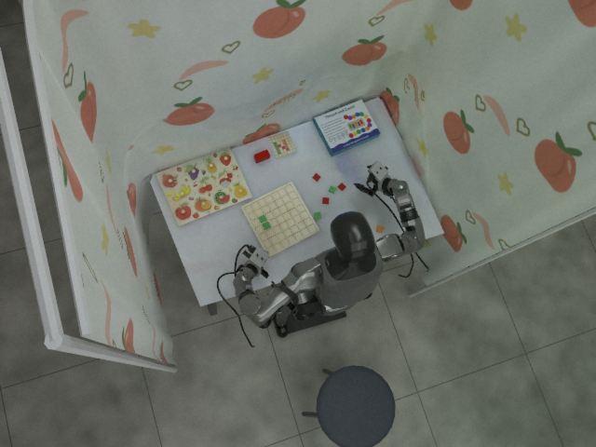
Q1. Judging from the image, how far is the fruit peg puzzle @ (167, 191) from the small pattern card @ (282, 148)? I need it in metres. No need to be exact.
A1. 0.5 m

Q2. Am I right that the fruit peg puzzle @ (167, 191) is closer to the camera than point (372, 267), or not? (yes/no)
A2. no

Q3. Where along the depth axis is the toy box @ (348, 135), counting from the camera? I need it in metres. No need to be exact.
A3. 2.2 m

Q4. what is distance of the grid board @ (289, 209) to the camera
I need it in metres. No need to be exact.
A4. 2.1 m

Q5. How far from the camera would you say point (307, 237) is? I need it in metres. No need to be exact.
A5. 2.1 m

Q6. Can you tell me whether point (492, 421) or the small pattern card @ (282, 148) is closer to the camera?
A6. the small pattern card @ (282, 148)

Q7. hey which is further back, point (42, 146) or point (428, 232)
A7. point (42, 146)

